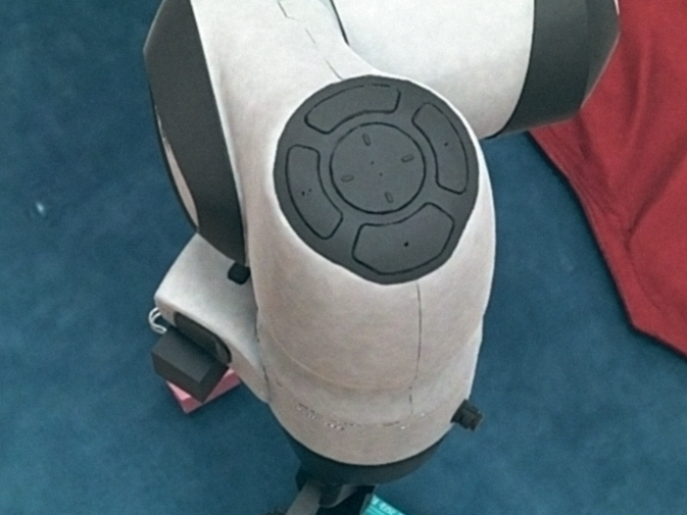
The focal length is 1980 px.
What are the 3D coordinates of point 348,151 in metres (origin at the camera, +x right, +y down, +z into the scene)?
(0.002, -0.035, 0.657)

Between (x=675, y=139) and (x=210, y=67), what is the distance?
16.77 inches

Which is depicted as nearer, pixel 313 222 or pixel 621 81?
pixel 313 222

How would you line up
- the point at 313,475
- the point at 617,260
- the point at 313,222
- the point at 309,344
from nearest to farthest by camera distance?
the point at 313,222 < the point at 309,344 < the point at 313,475 < the point at 617,260

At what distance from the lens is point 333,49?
2.266 ft

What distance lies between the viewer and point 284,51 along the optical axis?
695 millimetres

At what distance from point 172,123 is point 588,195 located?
38.5 cm

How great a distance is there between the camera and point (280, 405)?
2.567 ft

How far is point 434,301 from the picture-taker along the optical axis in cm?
66.8

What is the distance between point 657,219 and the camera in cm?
104.4

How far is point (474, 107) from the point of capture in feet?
2.427

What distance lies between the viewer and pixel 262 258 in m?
0.685

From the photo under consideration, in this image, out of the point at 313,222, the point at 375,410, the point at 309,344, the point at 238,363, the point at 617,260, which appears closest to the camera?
the point at 313,222

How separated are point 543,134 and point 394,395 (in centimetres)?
36.5

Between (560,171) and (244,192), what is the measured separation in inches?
15.21

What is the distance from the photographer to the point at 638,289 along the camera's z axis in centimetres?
102.9

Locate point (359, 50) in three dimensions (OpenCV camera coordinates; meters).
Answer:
(0.006, -0.075, 0.717)

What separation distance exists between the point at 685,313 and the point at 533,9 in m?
0.336

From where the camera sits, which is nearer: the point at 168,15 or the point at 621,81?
the point at 168,15

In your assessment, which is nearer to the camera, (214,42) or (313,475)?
(214,42)

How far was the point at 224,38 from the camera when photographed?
711 mm

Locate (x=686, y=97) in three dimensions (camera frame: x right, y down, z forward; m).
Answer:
(0.186, -0.087, 1.080)

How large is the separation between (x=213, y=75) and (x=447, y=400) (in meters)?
0.157
